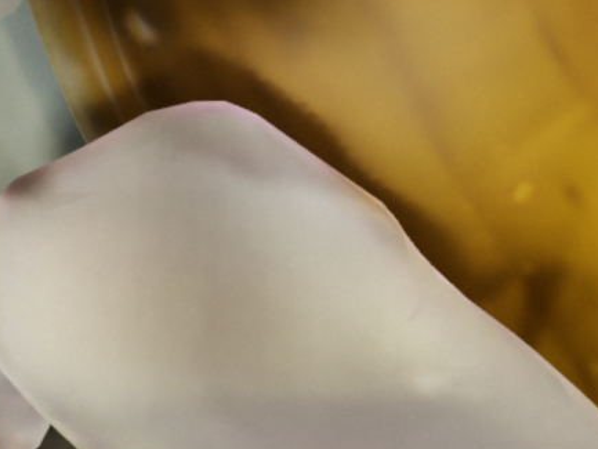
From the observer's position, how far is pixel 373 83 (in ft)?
0.340

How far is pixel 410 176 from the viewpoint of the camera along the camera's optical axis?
0.109 metres

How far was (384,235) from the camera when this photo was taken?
6.8 centimetres

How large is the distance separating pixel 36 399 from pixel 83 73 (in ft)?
0.161

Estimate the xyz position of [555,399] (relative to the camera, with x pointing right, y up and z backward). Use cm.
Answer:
(2.4, -1.6, -6.2)

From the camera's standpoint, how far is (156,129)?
0.070m

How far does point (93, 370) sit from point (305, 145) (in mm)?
50

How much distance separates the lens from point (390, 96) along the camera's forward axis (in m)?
0.104

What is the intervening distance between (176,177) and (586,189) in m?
0.072

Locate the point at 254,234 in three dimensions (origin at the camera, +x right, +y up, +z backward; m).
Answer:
(-0.004, -0.001, -0.066)

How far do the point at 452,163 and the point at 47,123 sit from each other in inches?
2.93

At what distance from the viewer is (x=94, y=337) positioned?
0.233 feet

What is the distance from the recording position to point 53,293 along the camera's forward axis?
0.072 m

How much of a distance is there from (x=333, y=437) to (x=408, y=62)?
59 millimetres

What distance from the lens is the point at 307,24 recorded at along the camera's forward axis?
0.101 metres

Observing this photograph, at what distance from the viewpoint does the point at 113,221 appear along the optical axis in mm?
69

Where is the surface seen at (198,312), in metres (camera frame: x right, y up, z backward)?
(-0.010, -0.009, -0.069)
